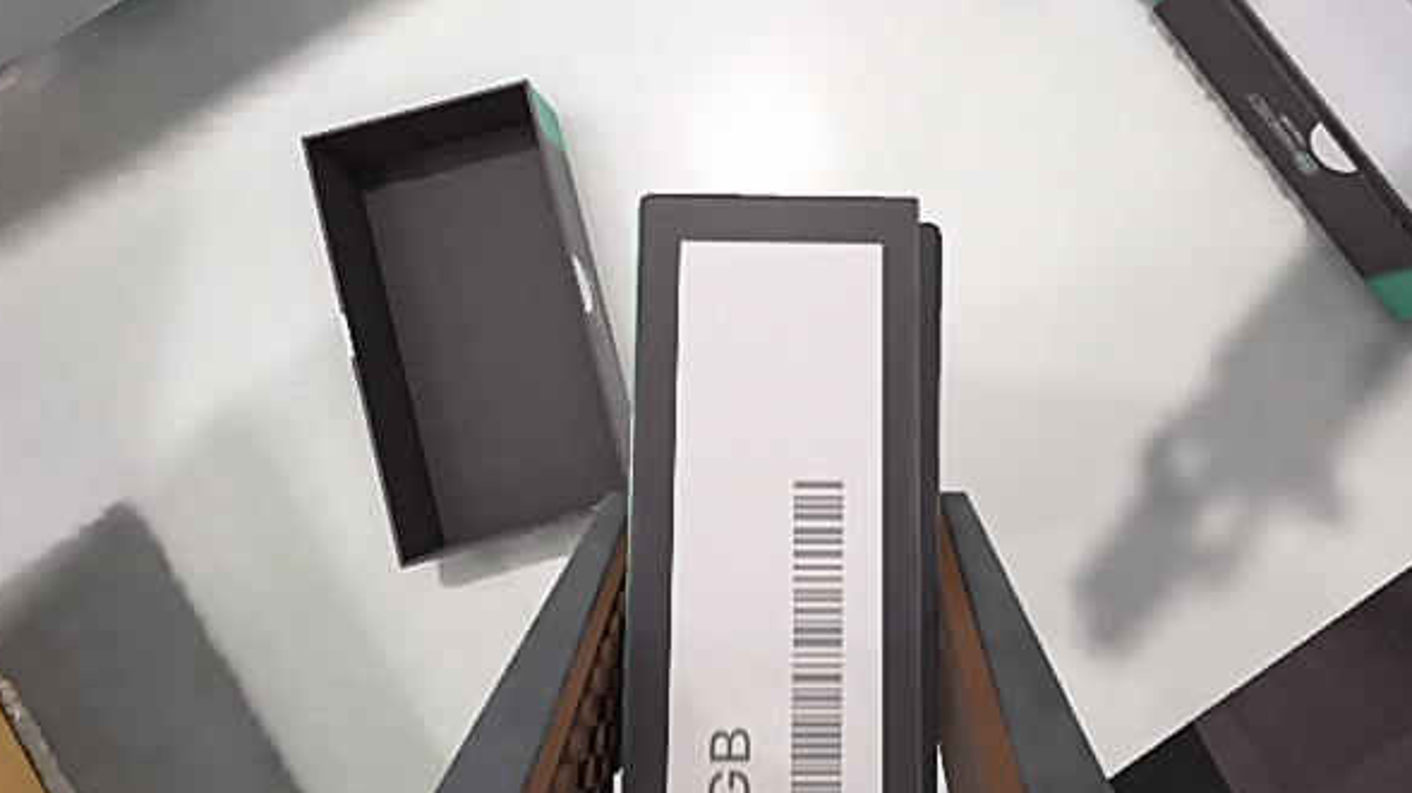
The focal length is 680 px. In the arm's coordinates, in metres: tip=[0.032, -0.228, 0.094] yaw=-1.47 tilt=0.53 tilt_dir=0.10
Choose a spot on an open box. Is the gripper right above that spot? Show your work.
Open box: pixel (1350, 73)
Where the gripper would land: (800, 468)
Gap right in the picture ~ 0.272 m
Gap up in the picture ~ 0.191 m
Picture right, in the arm's axes = (cos(yaw), sin(yaw)) = (cos(-1.47), sin(-1.47)) = (0.101, -0.995)
Picture up, in the arm's axes = (-sin(yaw), cos(yaw)) = (0.995, 0.101)
Move = gap right * picture right + gap up * picture up = 0.272 * (0.101, -0.995) + 0.191 * (0.995, 0.101) = (0.218, -0.251) m
New position = tip + move = (0.032, -0.228) + (0.218, -0.251) = (0.250, -0.479) m
Length of the move = sqrt(0.218**2 + (-0.251)**2) = 0.332 m
Lined up (within 0.02 m)? 0.332 >= 0.02, so no
